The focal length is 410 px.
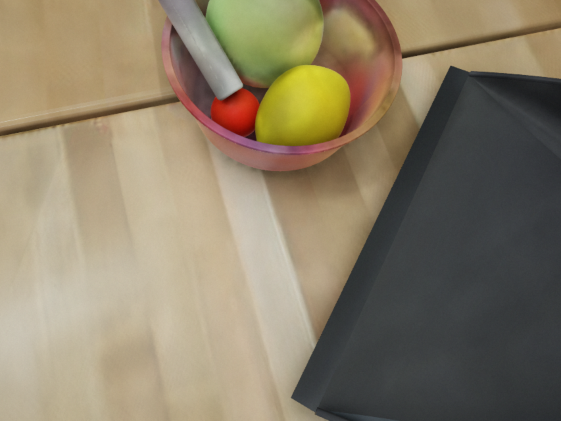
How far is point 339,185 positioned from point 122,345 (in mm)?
145

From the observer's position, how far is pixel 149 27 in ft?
0.858

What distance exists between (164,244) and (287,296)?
2.81 inches

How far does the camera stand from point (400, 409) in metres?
0.187

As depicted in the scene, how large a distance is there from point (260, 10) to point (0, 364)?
8.21 inches

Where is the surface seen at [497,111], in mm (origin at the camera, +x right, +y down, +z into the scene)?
(131, -60, 253)

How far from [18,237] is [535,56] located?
1.140 feet

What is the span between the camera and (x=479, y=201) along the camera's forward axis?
230mm

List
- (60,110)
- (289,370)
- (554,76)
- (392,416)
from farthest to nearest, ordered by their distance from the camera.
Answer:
(554,76) → (60,110) → (289,370) → (392,416)

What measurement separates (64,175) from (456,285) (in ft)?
0.710

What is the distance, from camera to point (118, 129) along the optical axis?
0.236m

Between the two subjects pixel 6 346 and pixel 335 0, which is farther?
pixel 335 0

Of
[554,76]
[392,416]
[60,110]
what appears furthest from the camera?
[554,76]

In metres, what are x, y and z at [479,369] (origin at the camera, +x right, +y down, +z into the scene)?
(0.094, 0.075, 0.198)

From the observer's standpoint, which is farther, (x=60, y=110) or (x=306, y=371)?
(x=60, y=110)

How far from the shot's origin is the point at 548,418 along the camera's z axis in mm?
195

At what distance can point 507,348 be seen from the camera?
0.669ft

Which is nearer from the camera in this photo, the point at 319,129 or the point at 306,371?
the point at 306,371

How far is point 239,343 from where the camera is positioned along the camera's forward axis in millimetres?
207

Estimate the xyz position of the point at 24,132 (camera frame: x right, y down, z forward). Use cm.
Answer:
(-14.5, -4.4, 22.8)

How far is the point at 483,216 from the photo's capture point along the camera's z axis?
0.744ft

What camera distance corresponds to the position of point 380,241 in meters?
0.214

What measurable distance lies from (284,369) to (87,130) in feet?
0.562
